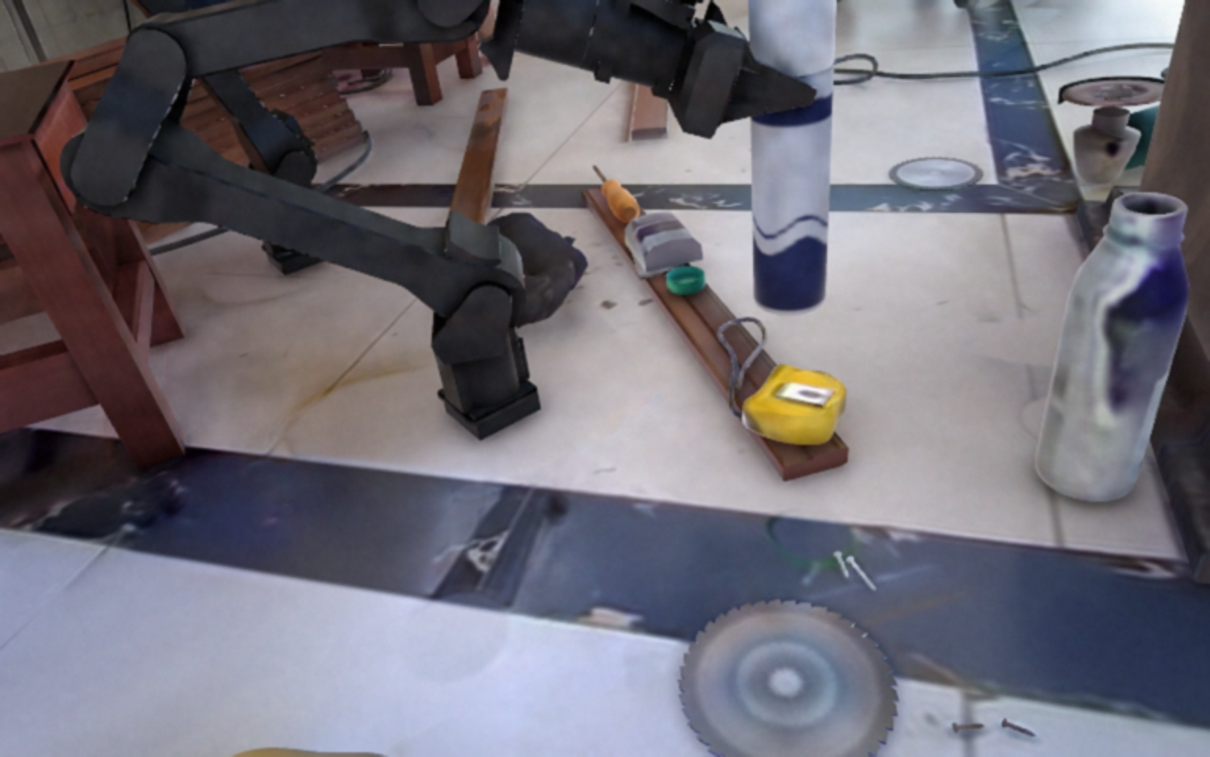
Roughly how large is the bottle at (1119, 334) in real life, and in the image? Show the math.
Physical size ≈ 19.9 cm
Edges: (1078, 498), (1155, 192)
Size in pixels = √((1155 − 1078)² + (498 − 192)²) = 316 px
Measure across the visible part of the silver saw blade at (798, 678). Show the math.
Physical size ≈ 11.7 cm
Edges: (682, 678), (894, 678)
Size in pixels = 894 − 682 = 212 px
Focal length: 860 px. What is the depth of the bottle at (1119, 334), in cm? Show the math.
Distance = focal length × physical size ÷ size in pixels = 860 × 19.9 ÷ 316 = 54.2 cm
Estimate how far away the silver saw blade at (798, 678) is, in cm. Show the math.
Distance = focal length × physical size ÷ size in pixels = 860 × 11.7 ÷ 212 = 47.5 cm
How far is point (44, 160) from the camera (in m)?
0.624
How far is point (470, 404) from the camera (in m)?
0.700
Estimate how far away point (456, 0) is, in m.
0.527
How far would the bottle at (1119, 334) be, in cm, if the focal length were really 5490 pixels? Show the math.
Distance = focal length × physical size ÷ size in pixels = 5490 × 19.9 ÷ 316 = 345.7 cm
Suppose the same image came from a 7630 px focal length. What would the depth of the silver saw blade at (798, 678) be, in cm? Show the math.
Distance = focal length × physical size ÷ size in pixels = 7630 × 11.7 ÷ 212 = 421.1 cm
